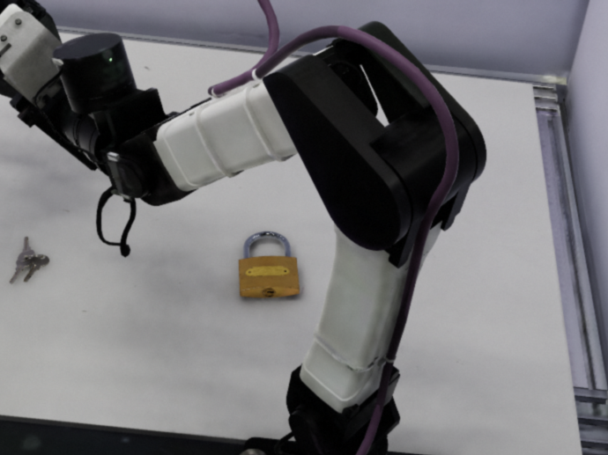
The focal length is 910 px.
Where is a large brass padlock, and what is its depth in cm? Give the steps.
Position in the image: (254, 282)
Opposite edges: (238, 266), (296, 262)
Span in the image = sqrt((296 - 238)^2 + (266 - 262)^2) = 58 px
Actual span: about 6.6 cm
Distance from the camera = focal length * actual span / span in the image = 910 * 6.6 / 58 = 103.6 cm
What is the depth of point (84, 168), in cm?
115.9
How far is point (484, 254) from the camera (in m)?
1.108
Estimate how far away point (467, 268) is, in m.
1.088
